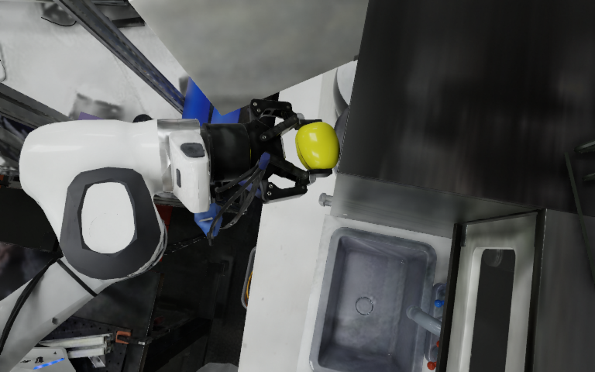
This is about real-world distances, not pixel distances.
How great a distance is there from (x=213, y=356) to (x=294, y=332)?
1.09 m

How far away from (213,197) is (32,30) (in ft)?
5.51

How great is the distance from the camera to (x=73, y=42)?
4.910 feet

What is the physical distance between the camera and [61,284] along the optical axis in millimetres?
398

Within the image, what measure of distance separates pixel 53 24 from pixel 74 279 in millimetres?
1643

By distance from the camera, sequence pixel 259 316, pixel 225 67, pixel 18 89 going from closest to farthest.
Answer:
pixel 225 67 → pixel 259 316 → pixel 18 89

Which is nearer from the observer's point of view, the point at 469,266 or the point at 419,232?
the point at 469,266

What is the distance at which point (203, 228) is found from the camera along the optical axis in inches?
18.37

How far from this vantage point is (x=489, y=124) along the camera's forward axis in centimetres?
24.9

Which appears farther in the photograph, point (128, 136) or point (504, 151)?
point (128, 136)

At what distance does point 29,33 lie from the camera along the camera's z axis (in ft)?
5.00

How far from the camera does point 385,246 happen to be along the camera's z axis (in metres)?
0.61

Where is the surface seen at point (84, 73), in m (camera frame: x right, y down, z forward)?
(-0.935, -0.496, 1.463)

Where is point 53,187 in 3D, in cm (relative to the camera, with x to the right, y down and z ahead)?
(-24.0, 0.2, 32.6)

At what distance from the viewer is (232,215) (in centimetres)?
206.0

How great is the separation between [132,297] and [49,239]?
1140mm

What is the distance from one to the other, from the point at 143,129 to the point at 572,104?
1.289 ft

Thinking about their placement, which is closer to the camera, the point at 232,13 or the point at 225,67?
the point at 232,13

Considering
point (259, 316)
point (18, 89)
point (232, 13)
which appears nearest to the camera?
point (232, 13)

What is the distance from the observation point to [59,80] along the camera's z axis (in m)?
1.47

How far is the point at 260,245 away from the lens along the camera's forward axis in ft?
3.73

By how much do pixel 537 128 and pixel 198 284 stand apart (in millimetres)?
2020

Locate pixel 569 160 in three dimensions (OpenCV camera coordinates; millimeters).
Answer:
(196, -19, 240)
